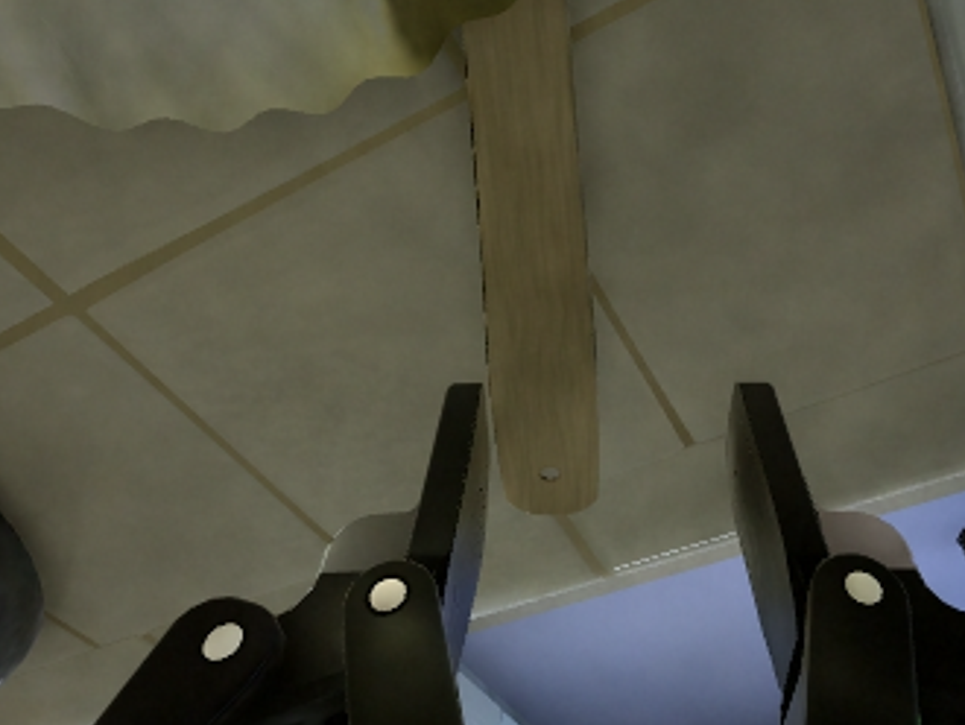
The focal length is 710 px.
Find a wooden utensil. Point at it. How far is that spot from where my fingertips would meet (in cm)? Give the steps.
Where the fingertips would meet: pixel (607, 410), depth ≈ 13.5 cm
Wooden utensil: pixel (527, 65), depth ≈ 13.0 cm
Ahead = object depth − fingertip depth = 13.0 − 13.5 = -0.5 cm
Right of the fingertips ≈ -1.5 cm
Down from the fingertips ≈ -6.4 cm
Total distance = √(ahead² + right² + down²) = √((-0.5)² + (-1.5)² + (-6.4)²) = 6.6 cm
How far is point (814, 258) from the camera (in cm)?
15.5
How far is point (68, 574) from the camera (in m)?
0.225
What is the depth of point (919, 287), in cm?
15.8
